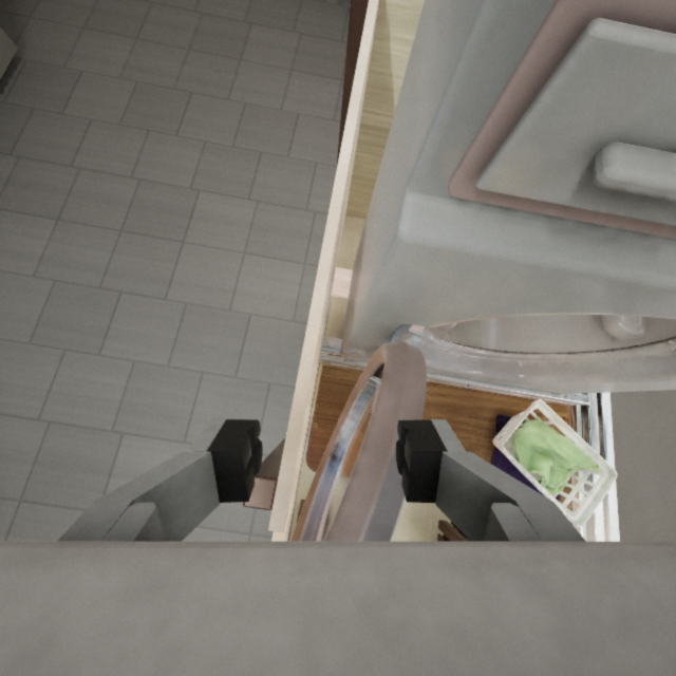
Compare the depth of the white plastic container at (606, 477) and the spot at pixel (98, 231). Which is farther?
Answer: the spot at pixel (98, 231)
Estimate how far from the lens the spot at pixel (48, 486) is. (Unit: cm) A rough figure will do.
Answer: approx. 118 centimeters
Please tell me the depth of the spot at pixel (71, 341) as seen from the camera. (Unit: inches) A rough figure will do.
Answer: approx. 51 inches
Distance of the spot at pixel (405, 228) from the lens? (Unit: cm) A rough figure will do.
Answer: approx. 13 centimeters
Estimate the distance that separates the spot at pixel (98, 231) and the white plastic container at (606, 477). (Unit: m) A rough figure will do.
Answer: approx. 1.99 meters
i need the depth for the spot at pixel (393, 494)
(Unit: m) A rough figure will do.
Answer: approx. 0.14 meters
